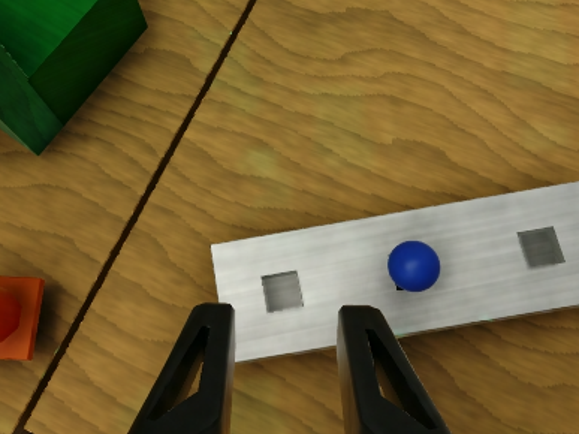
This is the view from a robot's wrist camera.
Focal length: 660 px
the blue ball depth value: 12.3 centimeters.
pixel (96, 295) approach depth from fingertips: 3.7 centimeters.
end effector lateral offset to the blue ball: Right: 2.5 centimeters.
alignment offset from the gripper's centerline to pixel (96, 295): Left: 4.0 centimeters, down: 2.7 centimeters.
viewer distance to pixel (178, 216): 14.6 centimeters.
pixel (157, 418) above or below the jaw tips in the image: Below.
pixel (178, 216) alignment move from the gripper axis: Left: 2.3 centimeters, down: 1.4 centimeters.
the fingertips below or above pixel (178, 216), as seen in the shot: Below.
